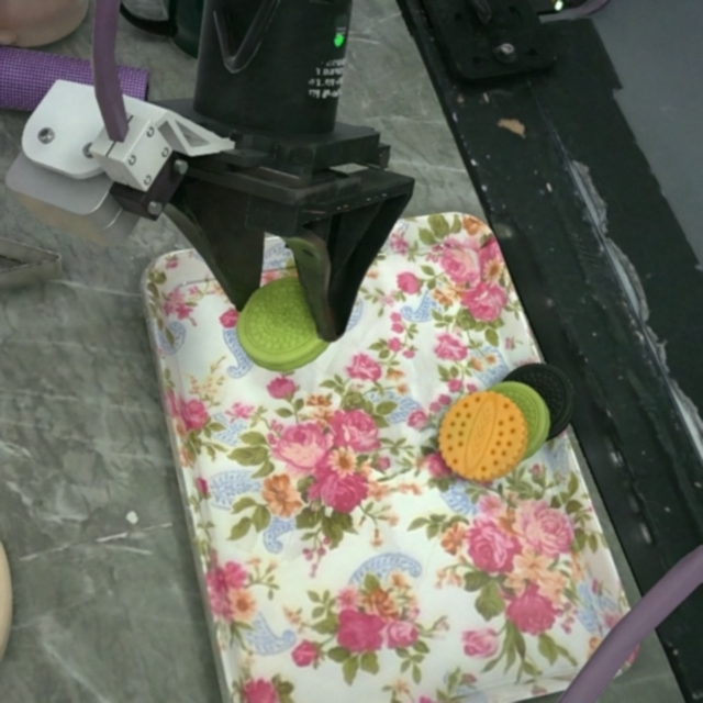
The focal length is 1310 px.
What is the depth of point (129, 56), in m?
0.862
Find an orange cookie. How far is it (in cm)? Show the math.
Location: (497, 447)
Edge pixels: (451, 468), (515, 404)
Apparent size = sqrt((515 - 451)^2 + (468 - 404)^2) = 91 px
True size: about 5.0 cm
Depth = focal length * true size / apparent size = 1310 * 5.0 / 91 = 72.0 cm
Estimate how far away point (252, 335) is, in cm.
58.4
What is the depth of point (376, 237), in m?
0.562
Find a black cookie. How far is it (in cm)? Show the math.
Location: (565, 395)
Edge pixels: (524, 364), (567, 427)
Apparent size = sqrt((567 - 524)^2 + (427 - 364)^2) = 76 px
True size: about 4.4 cm
Depth = focal length * true size / apparent size = 1310 * 4.4 / 76 = 75.8 cm
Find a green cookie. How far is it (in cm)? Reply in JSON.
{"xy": [278, 339], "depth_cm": 57.8}
